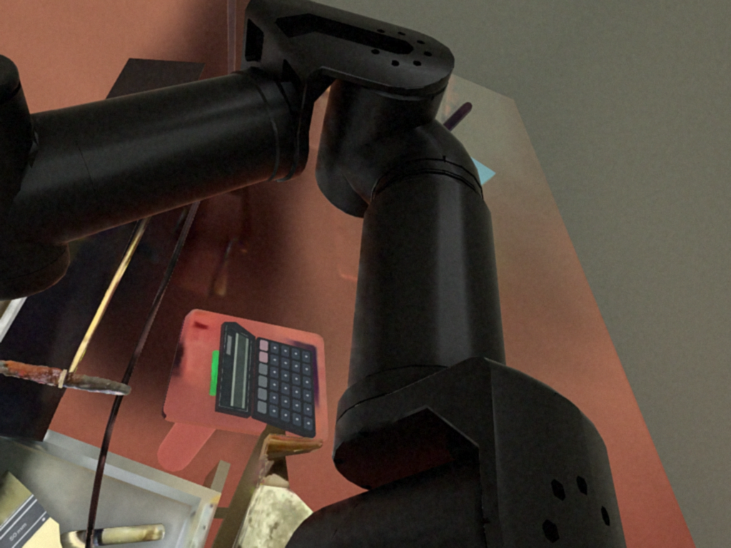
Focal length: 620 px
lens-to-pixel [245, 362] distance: 125.8 cm.
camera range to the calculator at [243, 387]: 122.2 cm.
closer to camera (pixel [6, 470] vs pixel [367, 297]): Pixel [367, 297].
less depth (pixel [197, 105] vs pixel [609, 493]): Pixel [609, 493].
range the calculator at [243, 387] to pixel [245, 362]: 5.7 cm.
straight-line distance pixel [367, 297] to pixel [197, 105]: 16.1 cm.
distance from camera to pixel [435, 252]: 33.4 cm.
